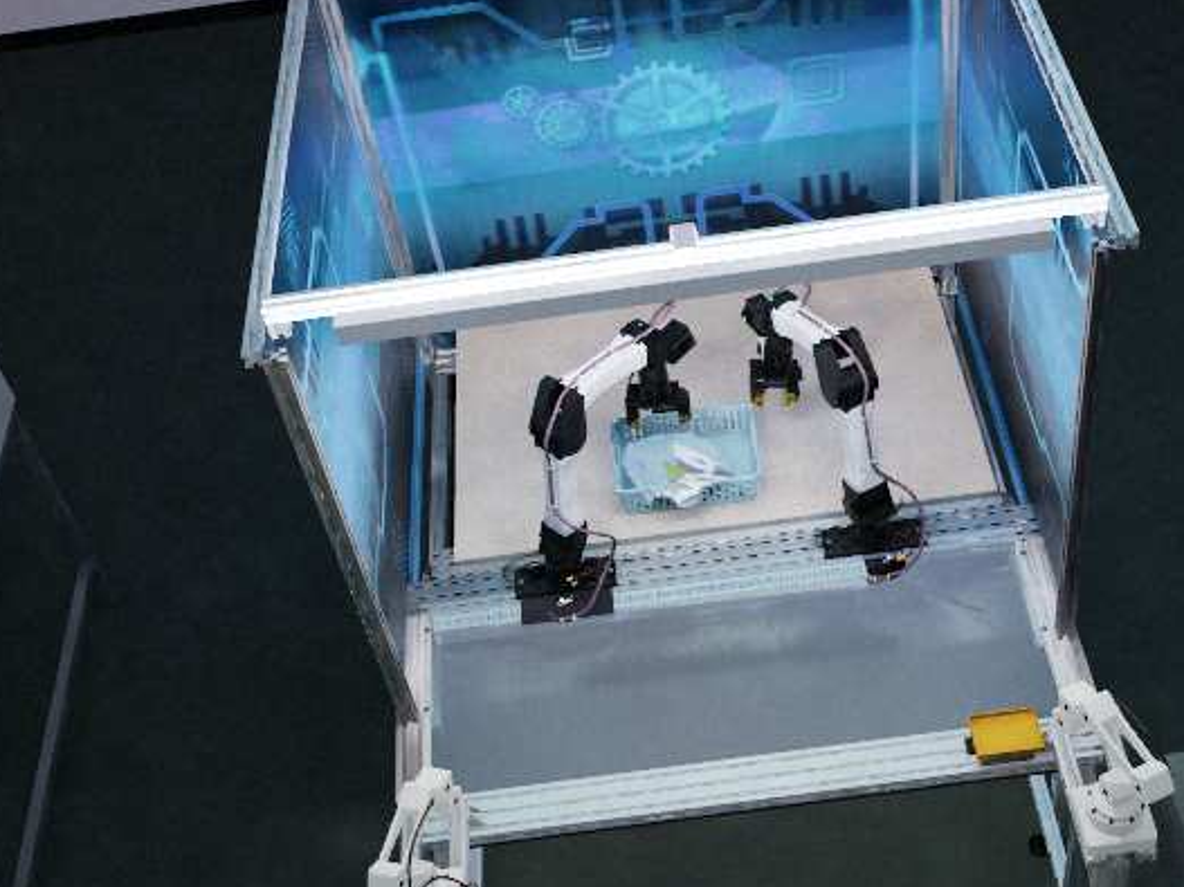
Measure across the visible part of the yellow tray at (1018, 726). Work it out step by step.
Actual span ~ 11.7 cm
Edge pixels: (973, 738), (1040, 729)
Span in pixels = sqrt((1040 - 973)**2 + (738 - 729)**2) = 68 px
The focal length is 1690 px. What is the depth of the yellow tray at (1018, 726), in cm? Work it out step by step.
Distance from the camera = focal length * actual span / span in pixels = 1690 * 11.7 / 68 = 290.8 cm
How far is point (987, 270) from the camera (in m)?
3.489
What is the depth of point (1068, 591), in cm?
301.4
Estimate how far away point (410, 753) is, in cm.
309.5
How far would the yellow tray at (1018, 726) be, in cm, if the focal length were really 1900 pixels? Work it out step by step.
Distance from the camera = focal length * actual span / span in pixels = 1900 * 11.7 / 68 = 326.9 cm
